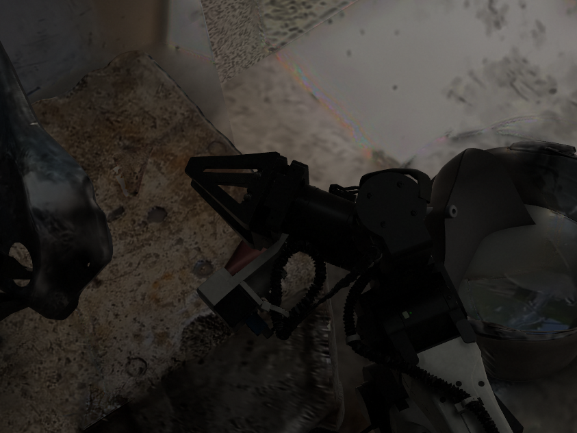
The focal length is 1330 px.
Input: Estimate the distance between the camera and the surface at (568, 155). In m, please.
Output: 1.73 meters
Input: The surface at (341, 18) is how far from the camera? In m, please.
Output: 2.19 meters
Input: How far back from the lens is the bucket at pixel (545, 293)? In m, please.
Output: 1.73 meters
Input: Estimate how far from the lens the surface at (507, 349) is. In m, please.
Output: 1.68 meters
